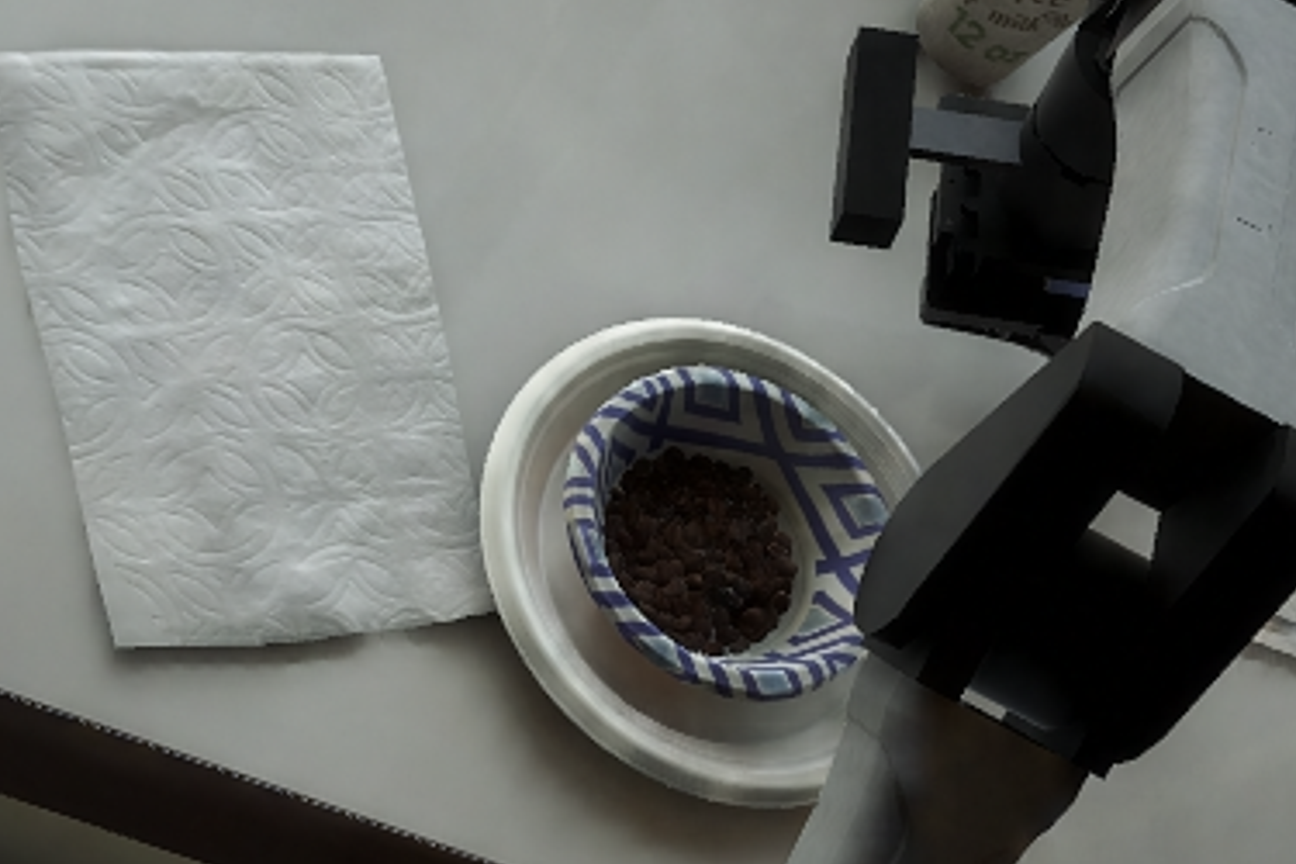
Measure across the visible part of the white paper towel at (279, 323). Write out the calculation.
Physical size ≈ 17.6 cm
Edges: (48, 370), (435, 293)
Size in pixels = √((435 - 48)² + (370 - 293)²) = 395 px
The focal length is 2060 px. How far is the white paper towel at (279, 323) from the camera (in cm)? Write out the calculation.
Distance from the camera = focal length × physical size / size in pixels = 2060 × 17.6 / 395 = 91.8 cm
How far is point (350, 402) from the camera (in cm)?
87.3
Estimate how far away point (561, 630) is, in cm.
85.6
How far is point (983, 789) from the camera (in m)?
0.618
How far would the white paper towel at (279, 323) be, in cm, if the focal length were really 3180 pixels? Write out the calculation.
Distance from the camera = focal length × physical size / size in pixels = 3180 × 17.6 / 395 = 141.7 cm
